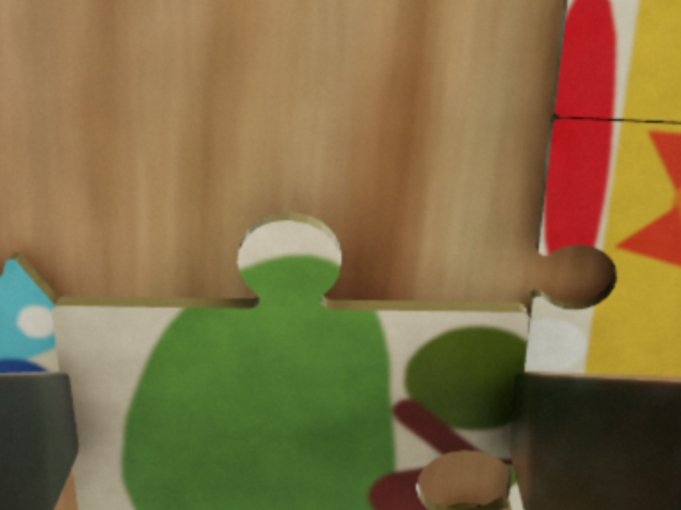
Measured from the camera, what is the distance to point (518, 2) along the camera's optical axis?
0.141 metres

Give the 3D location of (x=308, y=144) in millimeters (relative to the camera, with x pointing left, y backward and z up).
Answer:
(5, -150, 17)

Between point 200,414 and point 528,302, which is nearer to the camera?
point 200,414

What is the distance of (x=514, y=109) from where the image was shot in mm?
147

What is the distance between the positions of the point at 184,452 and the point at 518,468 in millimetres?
42

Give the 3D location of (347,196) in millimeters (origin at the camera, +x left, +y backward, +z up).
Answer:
(-1, -154, 9)

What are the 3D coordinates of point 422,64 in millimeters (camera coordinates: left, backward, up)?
(-12, -145, 28)

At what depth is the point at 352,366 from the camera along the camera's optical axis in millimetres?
121

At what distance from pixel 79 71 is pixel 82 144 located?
11 mm

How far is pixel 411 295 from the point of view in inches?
6.31

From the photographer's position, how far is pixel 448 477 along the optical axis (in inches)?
6.88

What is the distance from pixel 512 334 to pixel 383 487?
2.7 cm

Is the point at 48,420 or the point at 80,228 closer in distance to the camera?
the point at 48,420

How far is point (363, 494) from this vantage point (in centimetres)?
13.0

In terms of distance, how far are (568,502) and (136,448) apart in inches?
2.21

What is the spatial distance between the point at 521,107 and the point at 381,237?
0.097 feet

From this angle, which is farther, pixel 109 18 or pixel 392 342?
pixel 109 18

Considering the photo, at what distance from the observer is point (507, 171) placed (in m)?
0.151

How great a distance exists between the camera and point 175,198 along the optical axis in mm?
154

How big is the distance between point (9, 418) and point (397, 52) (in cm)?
7.5

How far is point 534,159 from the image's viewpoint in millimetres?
150
